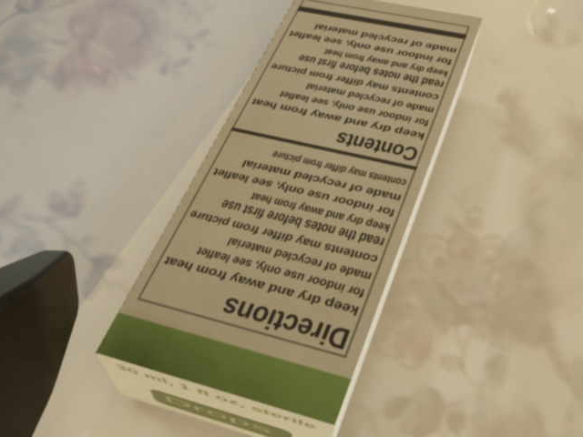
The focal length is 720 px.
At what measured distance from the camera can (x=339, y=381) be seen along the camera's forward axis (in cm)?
12.3

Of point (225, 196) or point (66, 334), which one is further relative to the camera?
point (225, 196)

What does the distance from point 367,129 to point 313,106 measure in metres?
0.013

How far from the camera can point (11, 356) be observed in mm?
89

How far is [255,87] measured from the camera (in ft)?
0.529

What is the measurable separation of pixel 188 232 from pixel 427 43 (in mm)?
71

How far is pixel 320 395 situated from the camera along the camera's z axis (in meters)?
0.122

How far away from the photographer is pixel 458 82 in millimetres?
158

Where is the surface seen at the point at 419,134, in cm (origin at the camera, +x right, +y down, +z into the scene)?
(2.7, -1.8, 15.1)

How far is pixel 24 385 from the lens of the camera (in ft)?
0.304

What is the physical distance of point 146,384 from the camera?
136 mm

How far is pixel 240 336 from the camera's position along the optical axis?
0.424 ft

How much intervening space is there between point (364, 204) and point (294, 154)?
1.9 cm

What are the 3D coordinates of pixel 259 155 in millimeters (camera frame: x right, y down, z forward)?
(-7, -13, 151)

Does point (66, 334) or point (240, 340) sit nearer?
point (66, 334)

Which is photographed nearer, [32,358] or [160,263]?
[32,358]

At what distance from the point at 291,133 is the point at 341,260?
1.30 inches
